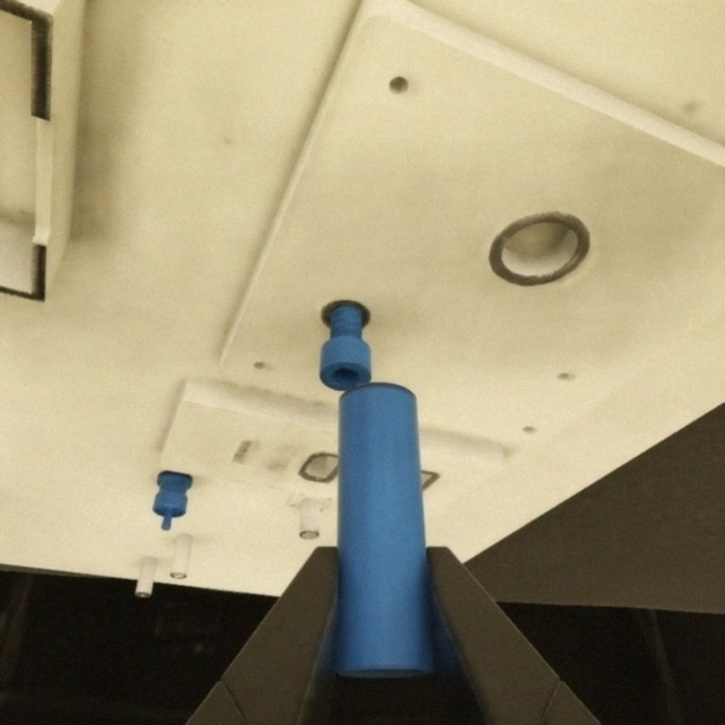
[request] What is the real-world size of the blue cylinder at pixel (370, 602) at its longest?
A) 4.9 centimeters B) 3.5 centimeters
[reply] A
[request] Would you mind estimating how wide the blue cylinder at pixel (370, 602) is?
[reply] 1.5 centimeters
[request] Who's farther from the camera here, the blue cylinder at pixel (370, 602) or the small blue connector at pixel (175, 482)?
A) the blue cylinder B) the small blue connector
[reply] B
